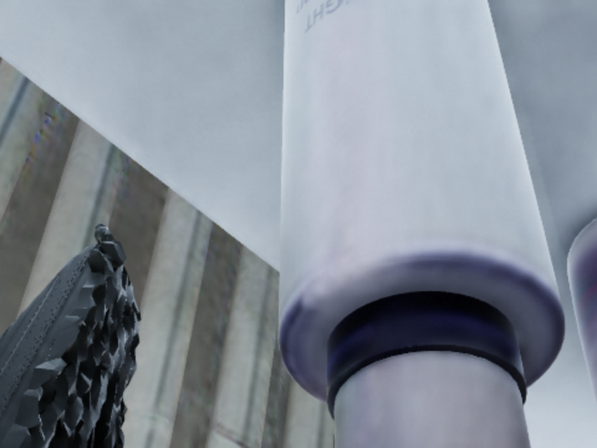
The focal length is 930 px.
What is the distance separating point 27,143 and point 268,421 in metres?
0.24

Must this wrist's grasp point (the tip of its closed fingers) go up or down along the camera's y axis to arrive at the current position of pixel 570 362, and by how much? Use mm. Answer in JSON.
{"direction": "down", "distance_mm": 33}

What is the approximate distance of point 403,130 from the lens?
120 millimetres

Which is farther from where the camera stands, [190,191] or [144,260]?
[144,260]

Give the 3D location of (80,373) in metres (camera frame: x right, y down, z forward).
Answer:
(-0.021, 0.015, 0.091)

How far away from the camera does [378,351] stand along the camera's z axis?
4.16 inches

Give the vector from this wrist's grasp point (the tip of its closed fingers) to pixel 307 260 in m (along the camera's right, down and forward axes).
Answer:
(-0.009, -0.001, -0.005)

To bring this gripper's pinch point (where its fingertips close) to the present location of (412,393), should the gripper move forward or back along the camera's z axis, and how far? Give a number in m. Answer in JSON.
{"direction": "back", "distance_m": 0.018}

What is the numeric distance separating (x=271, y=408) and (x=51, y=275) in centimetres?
22.1

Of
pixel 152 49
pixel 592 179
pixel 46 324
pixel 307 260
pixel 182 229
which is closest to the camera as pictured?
pixel 46 324

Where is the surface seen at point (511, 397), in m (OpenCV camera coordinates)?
(0.024, 0.019, 0.105)

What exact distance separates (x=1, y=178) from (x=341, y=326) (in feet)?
0.85

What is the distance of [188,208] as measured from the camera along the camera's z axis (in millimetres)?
429

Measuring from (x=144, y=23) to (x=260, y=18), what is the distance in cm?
2.3

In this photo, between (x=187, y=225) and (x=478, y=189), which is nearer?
(x=478, y=189)

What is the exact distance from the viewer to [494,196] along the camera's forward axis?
115 mm

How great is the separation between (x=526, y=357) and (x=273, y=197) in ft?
0.34

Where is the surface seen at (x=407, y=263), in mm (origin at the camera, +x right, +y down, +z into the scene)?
(12, 4, 106)

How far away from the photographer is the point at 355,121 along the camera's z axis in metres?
0.12

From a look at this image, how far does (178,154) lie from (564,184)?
8.7cm

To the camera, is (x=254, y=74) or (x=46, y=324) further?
(x=254, y=74)

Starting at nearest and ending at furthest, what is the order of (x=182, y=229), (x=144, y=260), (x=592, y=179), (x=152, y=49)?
(x=152, y=49)
(x=592, y=179)
(x=182, y=229)
(x=144, y=260)

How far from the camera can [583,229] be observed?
22.0cm

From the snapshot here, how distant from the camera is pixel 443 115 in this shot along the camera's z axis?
12.3cm

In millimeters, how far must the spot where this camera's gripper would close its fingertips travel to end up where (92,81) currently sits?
95

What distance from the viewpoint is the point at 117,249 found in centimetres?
10.6

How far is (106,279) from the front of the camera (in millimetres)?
102
